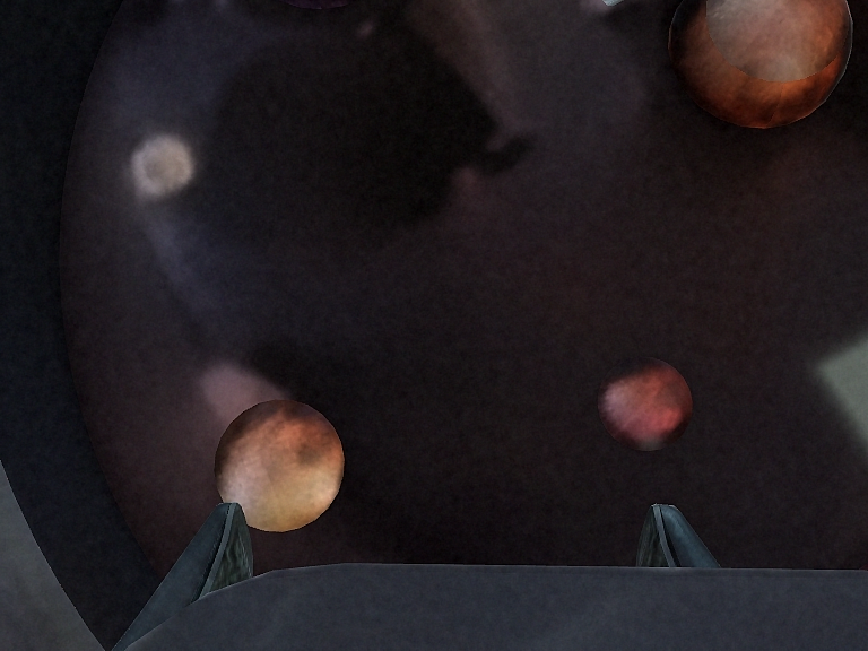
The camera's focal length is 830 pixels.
Forward distance along the approach axis, fingertips to the egg @ <269, 483> (m)? Round it. Reply in plain English.
Answer:
Along the tool axis, the egg @ <269, 483> sits beyond the tool tip by 0.05 m.
State the lateral offset of the egg @ <269, 483> with respect to the gripper tips. Answer in m. Round it. Reply in plain English.
Answer:
Lining my fingers up with the egg @ <269, 483> takes a sideways move of 0.04 m to the left.
What lateral correction lines the TCP up with the spot at <770, 3> (m)? Round it. Reply in plain English.
Answer:
To line the gripper up with the spot at <770, 3>, it needs to move 0.08 m to the right.
Does the TCP fall short of the spot at <80, 496> after 0.082 m along its heading? True or false?
Answer:
false
Is the spot at <558, 536> at a distance of less than 0.1 m from the tips of the gripper fingers? True or false?
Answer:
true
Tell me the distance between the camera and the spot at <770, 3>. Answer in m. Round it. Reply in plain English.
Answer:
The image puts the spot at <770, 3> at a depth of 0.20 m.
what's the side-to-side gap from the fingers to the spot at <80, 496>
Answer in m. Round it. Reply in plain English.
Answer:
The horizontal offset in the image from the tool tip to the spot at <80, 496> is 0.08 m to the left.
